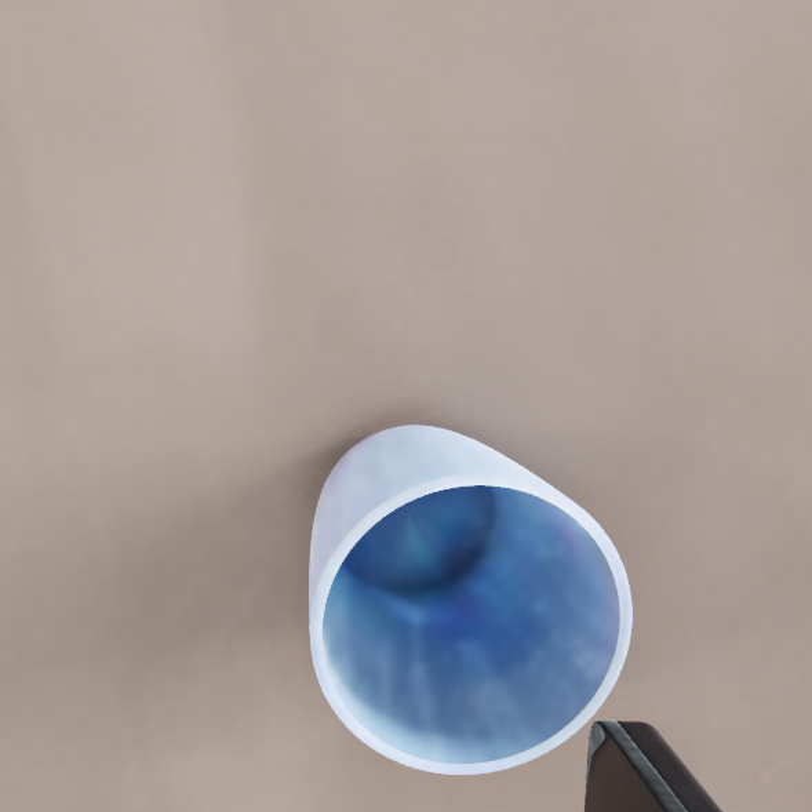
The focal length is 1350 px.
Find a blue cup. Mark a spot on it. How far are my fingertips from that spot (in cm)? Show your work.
Where the fingertips would meet: pixel (198, 760), depth ≈ 16.1 cm
Blue cup: pixel (477, 623), depth ≈ 40.2 cm
Forward = object depth − fingertip depth = 40.2 − 16.1 = 24.1 cm
Right of the fingertips ≈ 8.0 cm
Down from the fingertips ≈ 0.1 cm
Distance = √(forward² + right² + down²) = √(24.1² + 8.0² + 0.1²) = 25.4 cm
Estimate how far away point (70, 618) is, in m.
0.44
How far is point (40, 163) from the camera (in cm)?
39.6
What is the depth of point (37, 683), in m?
0.45
